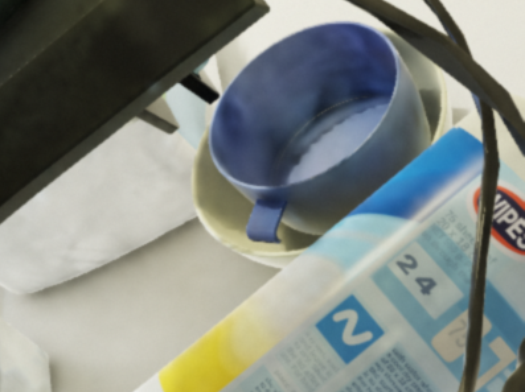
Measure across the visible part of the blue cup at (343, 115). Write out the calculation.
Actual size: about 10.7 cm
Opposite edges: (224, 175), (413, 80)
Size in pixels = sqrt((413 - 224)^2 + (175 - 80)^2) = 212 px
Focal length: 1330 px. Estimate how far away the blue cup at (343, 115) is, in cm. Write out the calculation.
Distance = focal length * actual size / size in pixels = 1330 * 10.7 / 212 = 67.1 cm
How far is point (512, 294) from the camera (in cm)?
50.0
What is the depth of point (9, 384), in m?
0.698
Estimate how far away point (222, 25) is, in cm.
44.7
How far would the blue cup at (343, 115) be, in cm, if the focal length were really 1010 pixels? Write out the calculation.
Distance = focal length * actual size / size in pixels = 1010 * 10.7 / 212 = 51.0 cm
